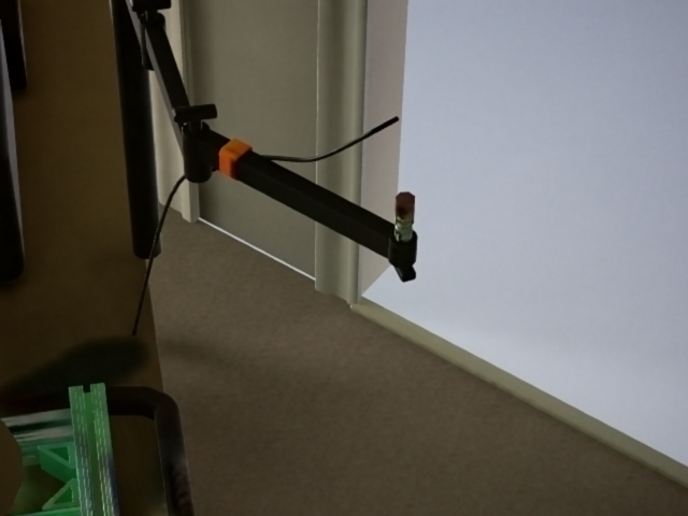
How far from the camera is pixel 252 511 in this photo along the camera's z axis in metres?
2.976

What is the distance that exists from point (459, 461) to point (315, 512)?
25.4cm

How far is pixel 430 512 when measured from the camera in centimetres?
298.1

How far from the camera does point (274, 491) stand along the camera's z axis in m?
3.004

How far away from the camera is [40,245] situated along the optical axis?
2.209 meters

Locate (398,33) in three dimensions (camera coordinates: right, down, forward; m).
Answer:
(0.085, -0.352, 2.976)

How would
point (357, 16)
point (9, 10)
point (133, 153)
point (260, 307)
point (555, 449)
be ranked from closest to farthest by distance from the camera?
point (133, 153)
point (9, 10)
point (357, 16)
point (555, 449)
point (260, 307)

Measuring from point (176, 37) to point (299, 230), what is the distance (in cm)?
40.4

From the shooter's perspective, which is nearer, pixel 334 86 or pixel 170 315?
pixel 334 86

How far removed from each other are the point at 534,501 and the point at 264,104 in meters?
0.784

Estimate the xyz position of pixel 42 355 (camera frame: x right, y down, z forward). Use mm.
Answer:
(-333, 108, 2091)

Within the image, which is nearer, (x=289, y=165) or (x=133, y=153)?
(x=133, y=153)

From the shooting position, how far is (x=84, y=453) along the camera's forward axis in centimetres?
194.7

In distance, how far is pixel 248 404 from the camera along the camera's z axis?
313.0 cm

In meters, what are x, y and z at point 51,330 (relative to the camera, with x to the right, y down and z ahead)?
(-0.328, 0.081, 2.117)

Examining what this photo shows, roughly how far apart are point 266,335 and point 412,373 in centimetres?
26.1

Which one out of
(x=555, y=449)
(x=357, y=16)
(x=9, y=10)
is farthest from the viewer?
(x=555, y=449)

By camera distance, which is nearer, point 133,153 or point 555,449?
point 133,153

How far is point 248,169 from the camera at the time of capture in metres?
1.608

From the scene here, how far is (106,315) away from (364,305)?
1.187 m

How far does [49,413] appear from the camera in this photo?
6.502ft

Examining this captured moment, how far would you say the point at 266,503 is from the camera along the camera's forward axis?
298.7 cm

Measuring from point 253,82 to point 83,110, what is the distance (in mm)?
768
